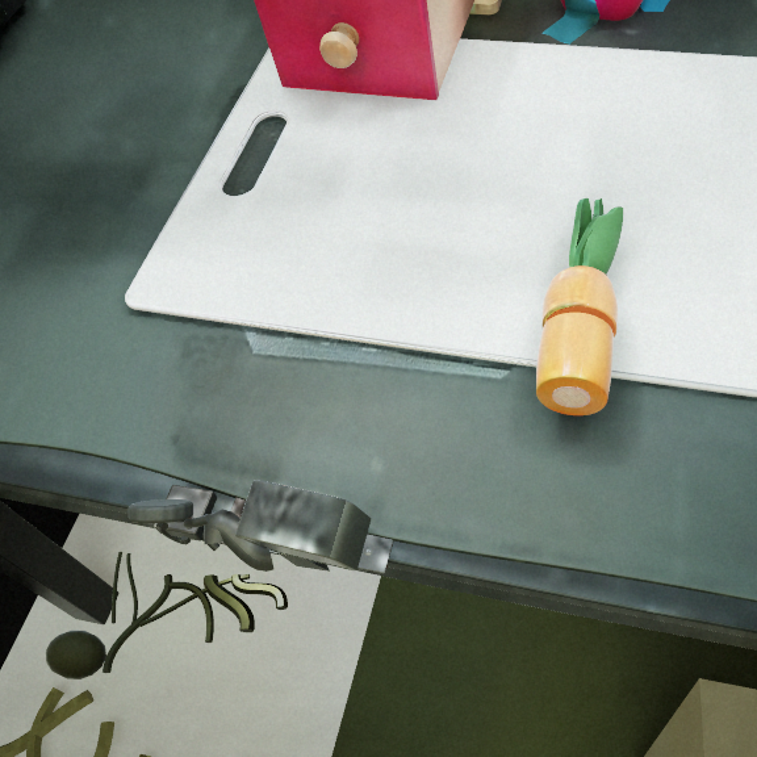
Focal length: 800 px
how wide the orange cylinder is? (in inches) Answer in a sentence.
=> A grasp on the orange cylinder requires a jaw opening of about 1.4 inches.
Compute the real length of the orange cylinder. (in inches) Answer in a sentence.
=> The estimate for the length of the orange cylinder is 2.0 inches.
Report the depth value at the orange cylinder. (in inches) Answer in a sentence.
=> In this image, the depth of the orange cylinder is roughly 14.7 inches.
